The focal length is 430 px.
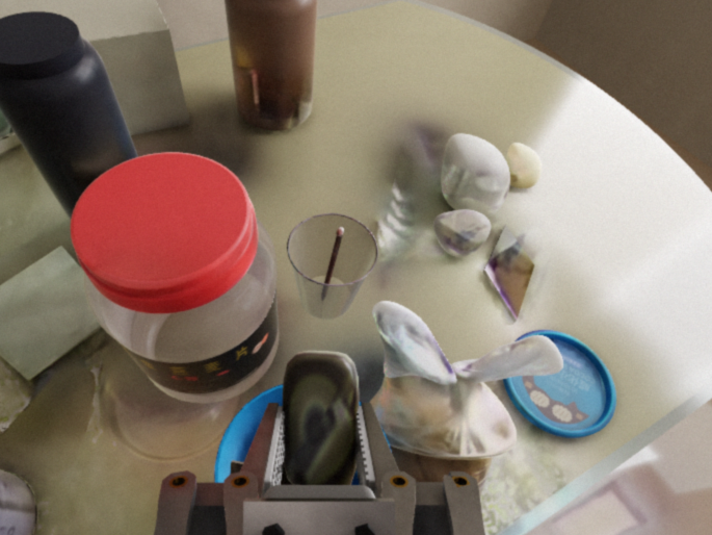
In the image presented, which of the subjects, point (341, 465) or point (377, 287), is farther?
point (377, 287)

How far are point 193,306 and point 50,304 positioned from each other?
25.2cm

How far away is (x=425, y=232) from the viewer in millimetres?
570

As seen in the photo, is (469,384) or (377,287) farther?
(377,287)

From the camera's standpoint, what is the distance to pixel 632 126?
0.761 m

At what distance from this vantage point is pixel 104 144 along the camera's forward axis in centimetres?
37.9

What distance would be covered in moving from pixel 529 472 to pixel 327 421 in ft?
1.021

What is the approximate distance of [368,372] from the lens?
44.5 centimetres

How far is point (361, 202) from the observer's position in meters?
0.586

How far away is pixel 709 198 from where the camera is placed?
2.238 feet

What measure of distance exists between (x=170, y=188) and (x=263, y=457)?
20.6 cm

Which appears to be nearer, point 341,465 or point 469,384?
point 341,465

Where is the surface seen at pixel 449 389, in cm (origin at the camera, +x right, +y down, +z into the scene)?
(6.7, 9.1, 31.6)

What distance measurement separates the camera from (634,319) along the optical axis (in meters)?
0.534

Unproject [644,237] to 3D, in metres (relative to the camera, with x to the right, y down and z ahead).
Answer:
(0.378, -0.034, 0.615)

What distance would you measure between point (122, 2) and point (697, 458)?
168.1 cm

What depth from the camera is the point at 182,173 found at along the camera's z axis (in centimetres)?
30.0
